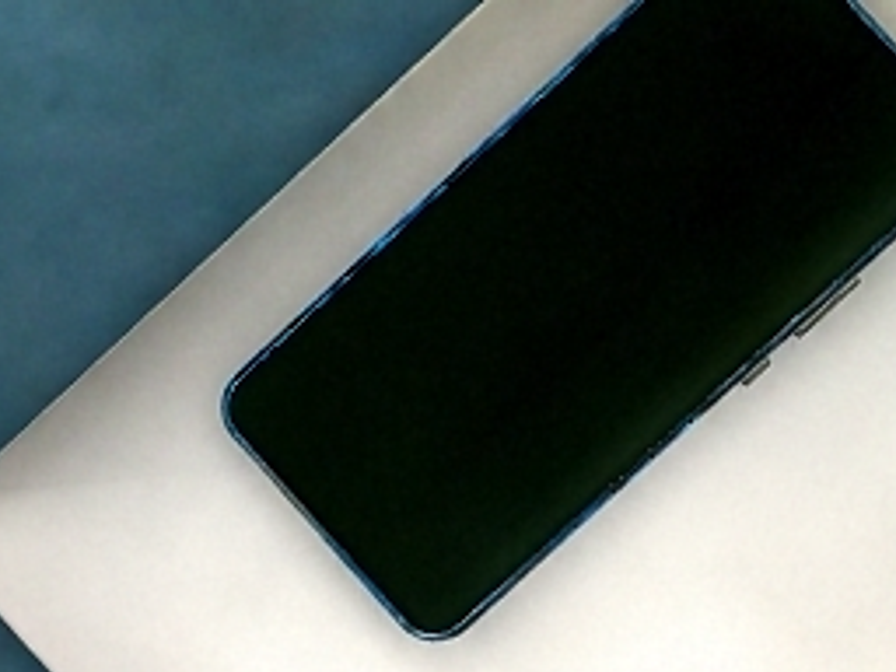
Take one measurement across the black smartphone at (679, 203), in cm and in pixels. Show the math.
True size ≈ 16.2 cm
Opposite edges: (322, 539), (875, 21)
Size in the image = √((875 − 322)² + (539 − 21)²) = 758 px
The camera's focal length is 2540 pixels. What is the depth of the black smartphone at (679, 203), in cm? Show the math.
Depth = focal length × true size ÷ size in the image = 2540 × 16.2 ÷ 758 = 54.3 cm
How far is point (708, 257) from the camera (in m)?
0.542
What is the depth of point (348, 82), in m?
0.570
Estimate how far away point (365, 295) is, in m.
0.548
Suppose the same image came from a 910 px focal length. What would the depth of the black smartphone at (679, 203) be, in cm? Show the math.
Depth = focal length × true size ÷ size in the image = 910 × 16.2 ÷ 758 = 19.4 cm
